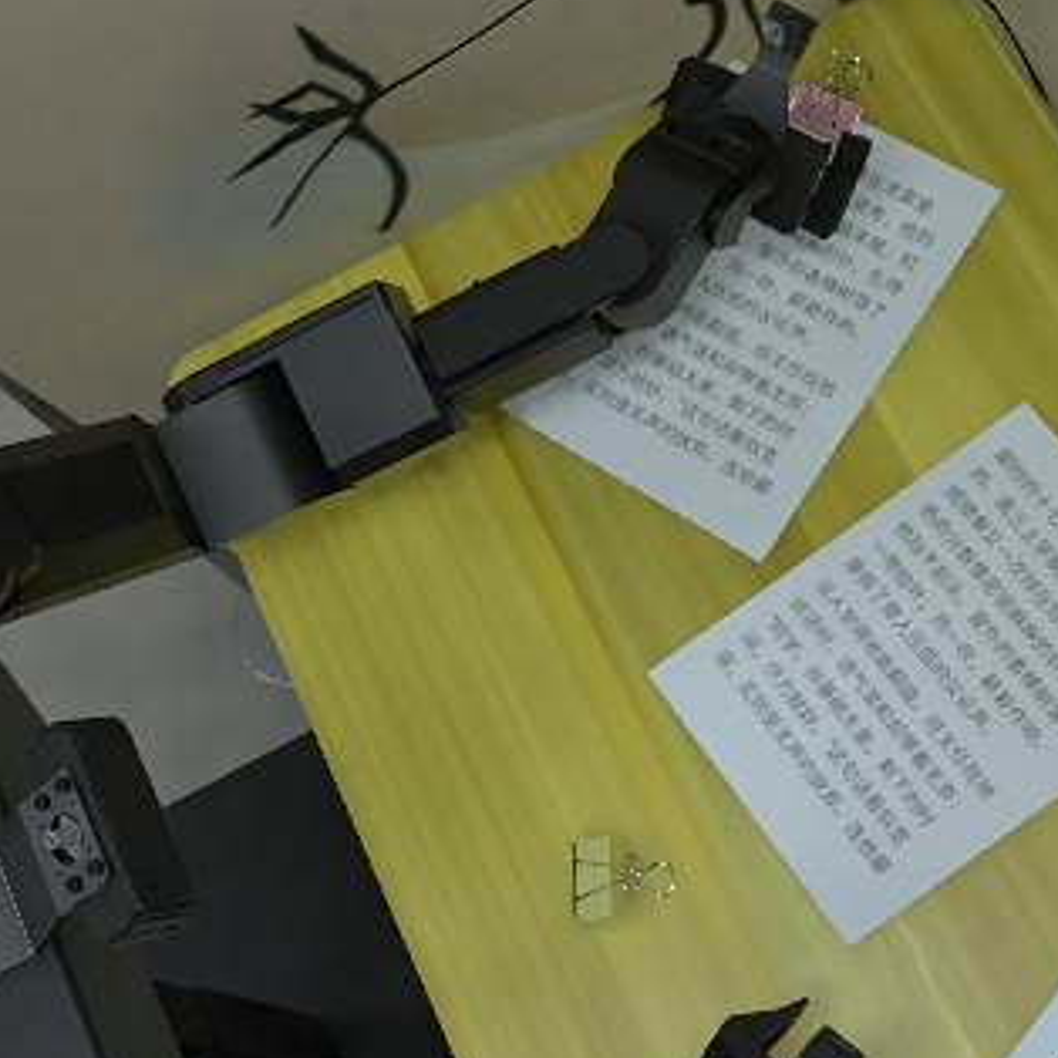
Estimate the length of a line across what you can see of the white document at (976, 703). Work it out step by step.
True span ≈ 20.5 cm
Endpoints: (851, 529), (1049, 805)
Apparent span = sqrt((1049 - 851)^2 + (805 - 529)^2) = 340 px
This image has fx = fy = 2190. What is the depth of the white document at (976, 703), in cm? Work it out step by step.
Distance = focal length * true span / apparent span = 2190 * 20.5 / 340 = 132.0 cm
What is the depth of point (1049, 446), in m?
1.380
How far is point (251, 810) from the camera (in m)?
1.955
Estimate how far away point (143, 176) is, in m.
1.313
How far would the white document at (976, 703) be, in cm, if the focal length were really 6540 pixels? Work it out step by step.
Distance = focal length * true span / apparent span = 6540 * 20.5 / 340 = 394.3 cm
